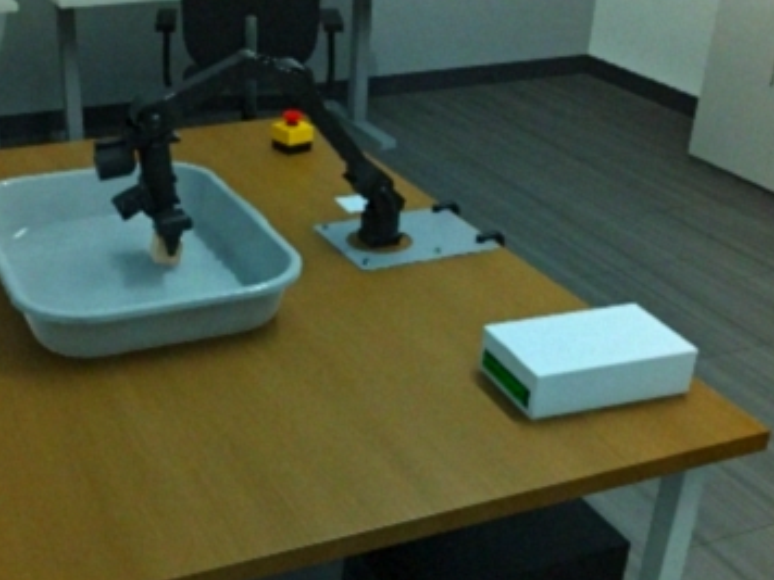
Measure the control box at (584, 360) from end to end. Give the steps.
Physical size ~ 29.1 cm
Edge pixels: (487, 375), (689, 345)
Size in the image = sqrt((689 - 487)**2 + (375 - 345)**2) = 204 px
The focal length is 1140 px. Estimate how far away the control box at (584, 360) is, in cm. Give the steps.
Depth = focal length * physical size / size in the image = 1140 * 29.1 / 204 = 162.6 cm
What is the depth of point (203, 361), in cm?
176.4
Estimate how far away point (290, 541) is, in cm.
137.8
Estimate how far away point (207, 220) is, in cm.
219.0
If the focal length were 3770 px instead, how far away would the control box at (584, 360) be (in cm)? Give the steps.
Depth = focal length * physical size / size in the image = 3770 * 29.1 / 204 = 537.8 cm
